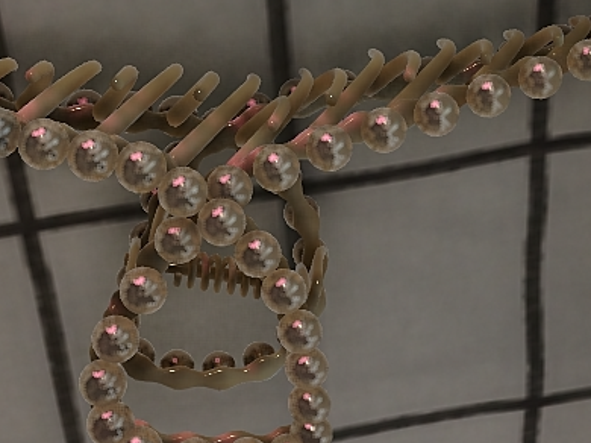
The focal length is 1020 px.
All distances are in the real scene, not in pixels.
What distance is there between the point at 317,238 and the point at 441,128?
33mm

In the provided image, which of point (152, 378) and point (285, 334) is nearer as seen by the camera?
point (285, 334)

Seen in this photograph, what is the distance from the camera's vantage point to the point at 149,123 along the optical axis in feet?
0.45

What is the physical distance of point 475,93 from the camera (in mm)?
124

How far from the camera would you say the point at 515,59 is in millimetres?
142

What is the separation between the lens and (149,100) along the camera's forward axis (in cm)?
11.8

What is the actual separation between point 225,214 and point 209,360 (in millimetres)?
43

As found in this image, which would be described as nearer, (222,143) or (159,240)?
(159,240)

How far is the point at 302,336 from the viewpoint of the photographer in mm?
117

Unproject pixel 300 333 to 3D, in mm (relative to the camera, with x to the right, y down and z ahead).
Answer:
(1, 13, 117)

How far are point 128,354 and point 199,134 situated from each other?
26 millimetres

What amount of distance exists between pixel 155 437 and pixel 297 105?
0.04 m

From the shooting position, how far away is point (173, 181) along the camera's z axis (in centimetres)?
11.1

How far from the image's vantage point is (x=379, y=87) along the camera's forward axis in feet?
0.46

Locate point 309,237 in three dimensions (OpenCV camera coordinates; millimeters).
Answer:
(2, 2, 147)

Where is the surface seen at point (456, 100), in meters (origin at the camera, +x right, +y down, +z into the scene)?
(0.020, -0.015, 0.126)

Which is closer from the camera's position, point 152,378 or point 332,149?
point 332,149

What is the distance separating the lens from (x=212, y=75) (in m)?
0.12

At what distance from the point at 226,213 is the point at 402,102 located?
1.05 inches

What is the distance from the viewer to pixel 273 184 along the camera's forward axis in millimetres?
115

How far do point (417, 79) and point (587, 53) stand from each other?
2.1cm
